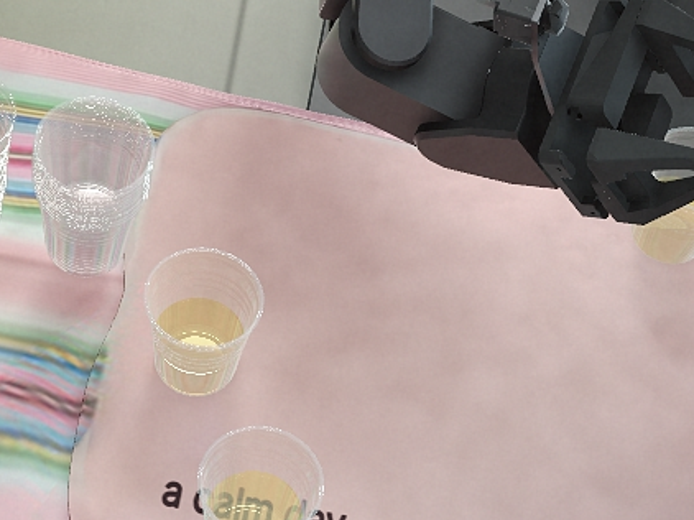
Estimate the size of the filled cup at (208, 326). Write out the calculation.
Actual size ≈ 8.6 cm
Edge pixels: (193, 248), (220, 389)
Size in pixels = sqrt((220 - 193)^2 + (389 - 248)^2) = 144 px
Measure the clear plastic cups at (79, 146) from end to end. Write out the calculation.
Actual size ≈ 6.7 cm
Edge pixels: (33, 146), (154, 146)
Size in pixels = 154 - 33 = 121 px
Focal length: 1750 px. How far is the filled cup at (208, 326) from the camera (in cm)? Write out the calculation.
Depth = focal length * actual size / size in pixels = 1750 * 8.6 / 144 = 104.5 cm
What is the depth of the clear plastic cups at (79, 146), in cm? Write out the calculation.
Depth = focal length * actual size / size in pixels = 1750 * 6.7 / 121 = 96.9 cm
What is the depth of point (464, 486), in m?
1.02
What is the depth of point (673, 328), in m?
1.11
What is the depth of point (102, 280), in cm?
105.8
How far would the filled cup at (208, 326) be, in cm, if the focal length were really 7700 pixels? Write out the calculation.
Depth = focal length * actual size / size in pixels = 7700 * 8.6 / 144 = 459.9 cm
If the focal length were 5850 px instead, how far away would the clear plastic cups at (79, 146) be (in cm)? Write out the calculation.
Depth = focal length * actual size / size in pixels = 5850 * 6.7 / 121 = 323.9 cm
